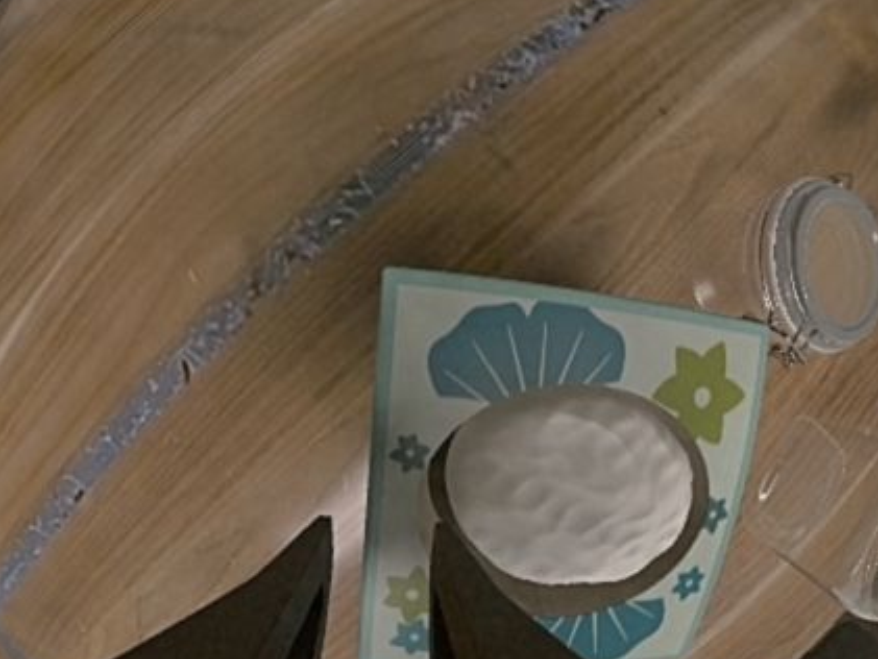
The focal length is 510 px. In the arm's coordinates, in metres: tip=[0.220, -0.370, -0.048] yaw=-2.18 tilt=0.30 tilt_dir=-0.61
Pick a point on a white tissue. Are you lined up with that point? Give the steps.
White tissue: at (530, 478)
Spot straight below the gripper: (385, 512)
Offset right in the picture ≈ 0.034 m
Offset up in the picture ≈ 0.012 m
Picture right, in the arm's axes = (cos(yaw), sin(yaw)) = (cos(-2.18), sin(-2.18)) = (-0.572, -0.820)
Picture up, in the arm's axes = (-sin(yaw), cos(yaw)) = (0.820, -0.572)
Move = offset right · picture right + offset up · picture up = 0.034 · (-0.572, -0.820) + 0.012 · (0.820, -0.572) = (-0.010, -0.035) m
Goal = tip + move = (0.220, -0.370) + (-0.010, -0.035) = (0.210, -0.405) m
Length of the move = √((-0.010)² + (-0.035)²) = 0.036 m
Lined up (within 0.02 m)? 0.036 ≥ 0.02, so no
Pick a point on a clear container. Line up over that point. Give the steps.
Clear container: at (818, 284)
Spot straight below the gripper: (385, 512)
Offset right in the picture ≈ 0.172 m
Offset up in the picture ≈ 0.077 m
Picture right, in the arm's axes = (cos(yaw), sin(yaw)) = (cos(-2.18), sin(-2.18)) = (-0.572, -0.820)
Picture up, in the arm's axes = (-sin(yaw), cos(yaw)) = (0.820, -0.572)
Move = offset right · picture right + offset up · picture up = 0.172 · (-0.572, -0.820) + 0.077 · (0.820, -0.572) = (-0.035, -0.185) m
Goal = tip + move = (0.220, -0.370) + (-0.035, -0.185) = (0.185, -0.555) m
Length of the move = √((-0.035)² + (-0.185)²) = 0.188 m
Lined up already (within 0.02 m)? 0.188 ≥ 0.02, so no
